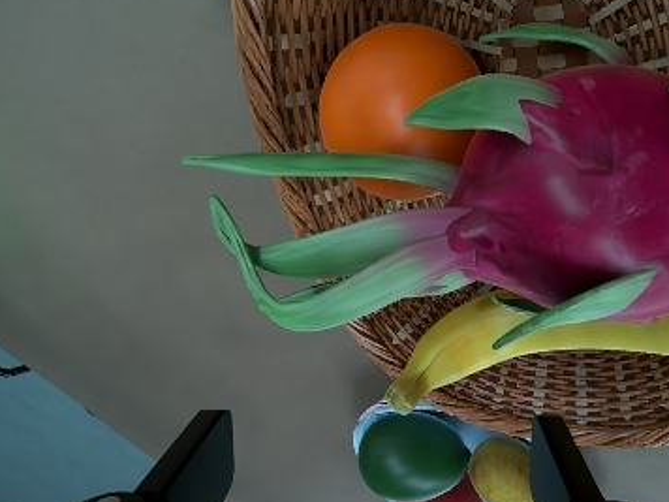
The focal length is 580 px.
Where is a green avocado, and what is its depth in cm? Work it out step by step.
Pixel: (427, 457)
Endpoints: (362, 434), (458, 482)
Span in the image = √((458 − 362)² + (482 − 434)²) = 107 px
True span ≈ 8.0 cm
Distance = focal length × true span ÷ span in the image = 580 × 8.0 ÷ 107 = 43.4 cm
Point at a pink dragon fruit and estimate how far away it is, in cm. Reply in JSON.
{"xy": [617, 160], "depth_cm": 18.1}
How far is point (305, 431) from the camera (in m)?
0.576
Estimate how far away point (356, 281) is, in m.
0.205
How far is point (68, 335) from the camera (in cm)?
58.4
